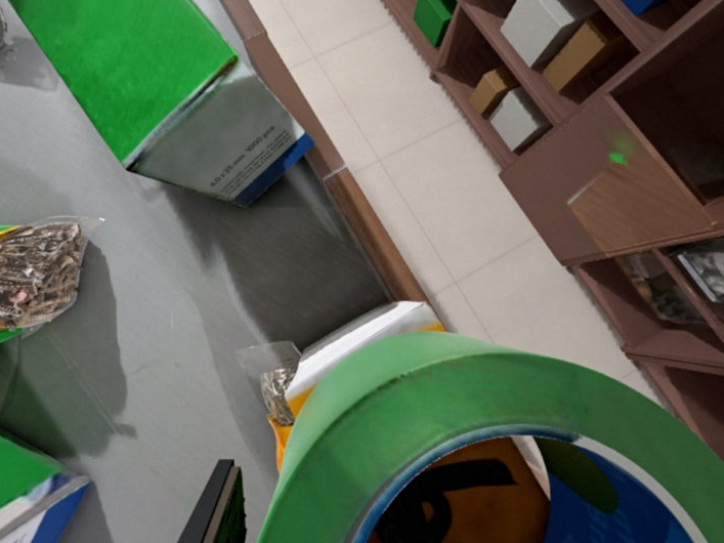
Question: I'm trying to aim at the green box at pixel (185, 73) — tell me the sideways and up/down shift.
(1) 5.5 centimeters to the left, 12.8 centimeters down (2) 5.5 centimeters to the right, 12.8 centimeters down (3) 5.5 centimeters to the left, 12.8 centimeters up (4) 5.5 centimeters to the right, 12.8 centimeters up
Answer: 3

Question: left/right distance from the fingertips to point (78, 9)
(1) 11.0 centimeters to the left (2) 11.0 centimeters to the right
Answer: 1

Question: point (248, 133) less than 30 centimeters from the end effector fingertips
(1) No (2) Yes
Answer: 2

